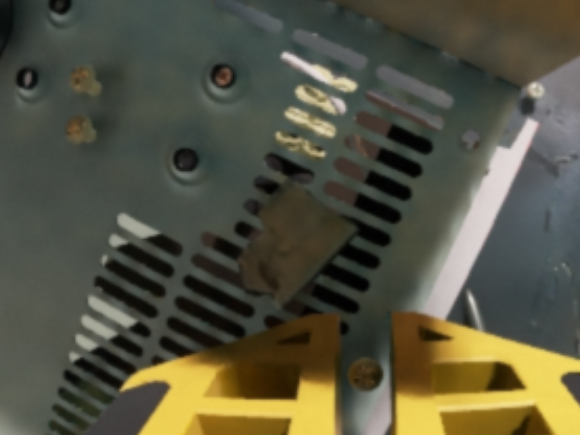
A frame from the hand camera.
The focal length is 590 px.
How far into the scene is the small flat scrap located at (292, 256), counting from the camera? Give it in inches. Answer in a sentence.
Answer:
The depth of the small flat scrap located at (292, 256) is 4.5 inches.
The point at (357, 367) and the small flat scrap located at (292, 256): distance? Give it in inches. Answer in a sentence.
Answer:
Between the point at (357, 367) and the small flat scrap located at (292, 256), the distance is 1.0 inches.
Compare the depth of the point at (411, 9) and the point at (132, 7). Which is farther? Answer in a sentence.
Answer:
Seen from the camera, of the point at (411, 9) and the point at (132, 7) the further one is the point at (132, 7).
